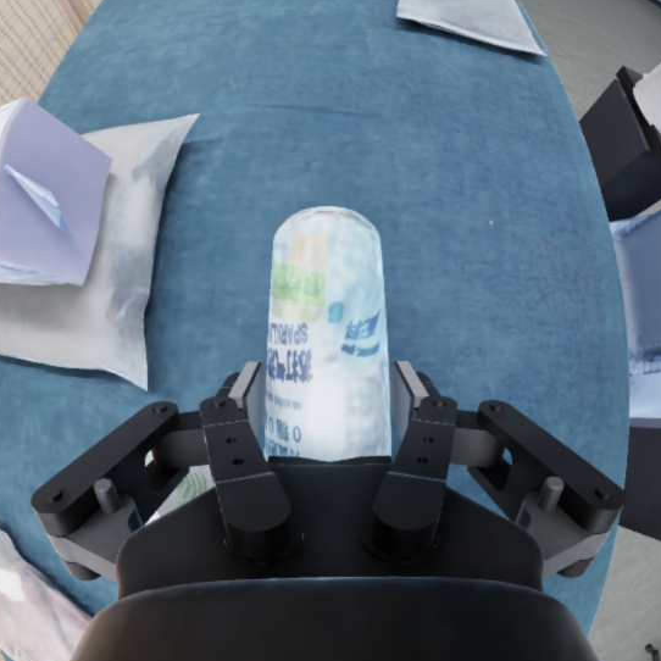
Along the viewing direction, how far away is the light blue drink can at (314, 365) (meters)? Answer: Somewhere near 0.138 meters.
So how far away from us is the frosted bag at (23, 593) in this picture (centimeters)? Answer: The frosted bag at (23, 593) sits about 18.6 centimeters away.
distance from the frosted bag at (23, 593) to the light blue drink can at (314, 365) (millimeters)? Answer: I get 359 millimeters.
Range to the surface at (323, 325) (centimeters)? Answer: Approximately 14.2 centimeters.
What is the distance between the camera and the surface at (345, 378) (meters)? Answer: Somewhere near 0.137 meters.
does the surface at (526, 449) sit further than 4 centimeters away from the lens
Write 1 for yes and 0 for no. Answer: 1
